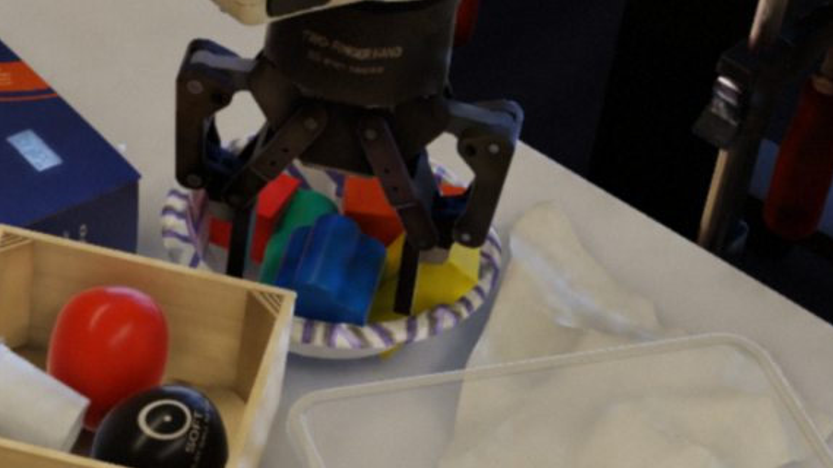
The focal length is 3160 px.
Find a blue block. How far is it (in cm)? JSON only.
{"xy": [326, 247], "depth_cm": 134.9}
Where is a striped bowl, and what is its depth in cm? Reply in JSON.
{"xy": [328, 341], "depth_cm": 134.8}
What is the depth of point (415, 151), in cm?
129.3
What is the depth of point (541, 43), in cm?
288.8
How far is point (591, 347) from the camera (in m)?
1.368
